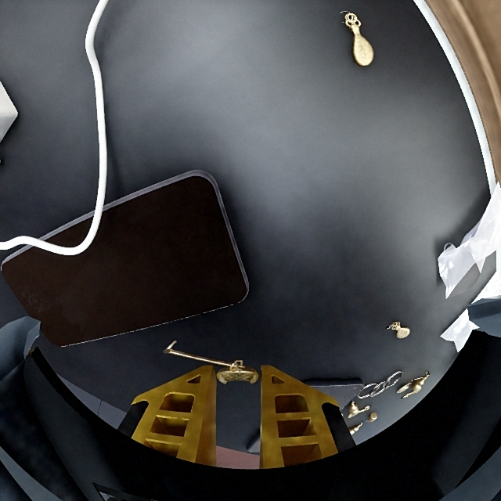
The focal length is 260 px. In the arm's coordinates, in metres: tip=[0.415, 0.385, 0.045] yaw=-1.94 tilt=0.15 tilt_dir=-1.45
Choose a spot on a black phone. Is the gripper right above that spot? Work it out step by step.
Black phone: pixel (149, 238)
Going straight down, the gripper lands at: (229, 295)
Error right in the image ≈ -0.038 m
Error up in the image ≈ 0.045 m
Image right, in the arm's axes = (cos(yaw), sin(yaw)) = (cos(-1.94), sin(-1.94)) = (-0.361, -0.933)
Image up, in the arm's axes = (-sin(yaw), cos(yaw)) = (0.933, -0.361)
Move = error right * image right + error up * image up = -0.038 * (-0.361, -0.933) + 0.045 * (0.933, -0.361) = (0.056, 0.019) m
New position = tip + move = (0.415, 0.385) + (0.056, 0.019) = (0.471, 0.404) m
Length of the move = sqrt(0.056^2 + 0.019^2) = 0.059 m
Lined up (within 0.02 m)? 0.059 >= 0.02, so no
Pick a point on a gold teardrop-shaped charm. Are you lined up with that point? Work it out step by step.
Gold teardrop-shaped charm: pixel (365, 56)
Going straight down, the gripper lands at: (229, 295)
Error right in the image ≈ 0.070 m
Error up in the image ≈ 0.138 m
Image right, in the arm's axes = (cos(yaw), sin(yaw)) = (cos(-1.94), sin(-1.94)) = (-0.361, -0.933)
Image up, in the arm's axes = (-sin(yaw), cos(yaw)) = (0.933, -0.361)
Move = error right * image right + error up * image up = 0.070 * (-0.361, -0.933) + 0.138 * (0.933, -0.361) = (0.103, -0.115) m
New position = tip + move = (0.415, 0.385) + (0.103, -0.115) = (0.518, 0.270) m
Length of the move = sqrt(0.103^2 + (-0.115)^2) = 0.154 m
Lined up (within 0.02 m)? 0.154 >= 0.02, so no
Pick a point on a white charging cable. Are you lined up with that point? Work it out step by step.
White charging cable: pixel (103, 169)
Going straight down, the gripper lands at: (229, 295)
Error right in the image ≈ -0.053 m
Error up in the image ≈ 0.081 m
Image right, in the arm's axes = (cos(yaw), sin(yaw)) = (cos(-1.94), sin(-1.94)) = (-0.361, -0.933)
Image up, in the arm's axes = (-sin(yaw), cos(yaw)) = (0.933, -0.361)
Move = error right * image right + error up * image up = -0.053 * (-0.361, -0.933) + 0.081 * (0.933, -0.361) = (0.095, 0.020) m
New position = tip + move = (0.415, 0.385) + (0.095, 0.020) = (0.510, 0.405) m
Length of the move = sqrt(0.095^2 + 0.020^2) = 0.097 m
Lined up (within 0.02 m)? 0.097 >= 0.02, so no
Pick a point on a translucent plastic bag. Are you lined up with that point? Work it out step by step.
Translucent plastic bag: pixel (475, 250)
Going straight down, the gripper lands at: (229, 295)
Error right in the image ≈ 0.167 m
Error up in the image ≈ 0.035 m
Image right, in the arm's axes = (cos(yaw), sin(yaw)) = (cos(-1.94), sin(-1.94)) = (-0.361, -0.933)
Image up, in the arm's axes = (-sin(yaw), cos(yaw)) = (0.933, -0.361)
Move = error right * image right + error up * image up = 0.167 * (-0.361, -0.933) + 0.035 * (0.933, -0.361) = (-0.028, -0.168) m
New position = tip + move = (0.415, 0.385) + (-0.028, -0.168) = (0.387, 0.217) m
Length of the move = sqrt((-0.028)^2 + (-0.168)^2) = 0.170 m
Lined up (within 0.02 m)? 0.170 >= 0.02, so no
